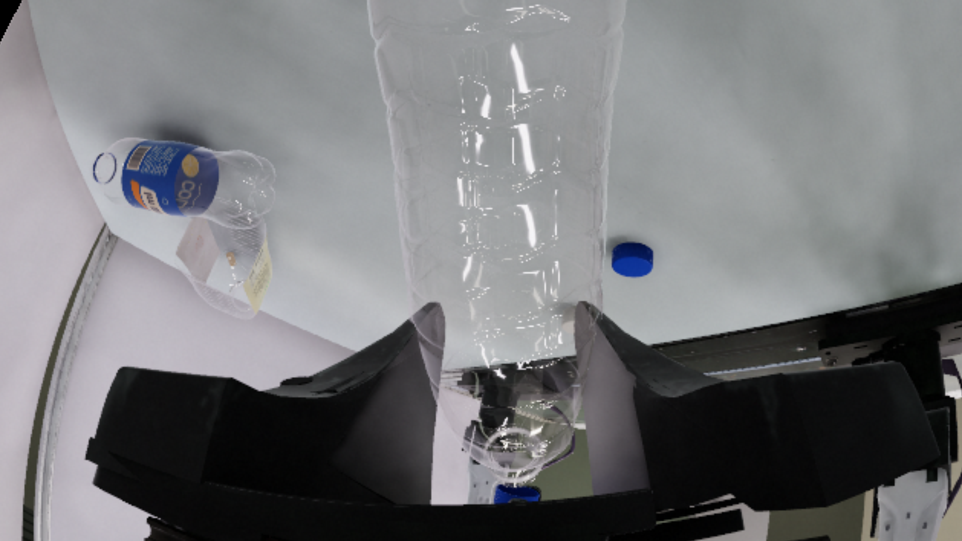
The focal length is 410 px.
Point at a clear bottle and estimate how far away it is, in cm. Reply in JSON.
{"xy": [230, 191], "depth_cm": 21.1}
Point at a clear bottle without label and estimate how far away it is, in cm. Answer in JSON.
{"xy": [490, 90], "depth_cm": 6.5}
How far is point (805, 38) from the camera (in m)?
0.116
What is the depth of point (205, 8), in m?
0.127
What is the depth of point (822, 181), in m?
0.182
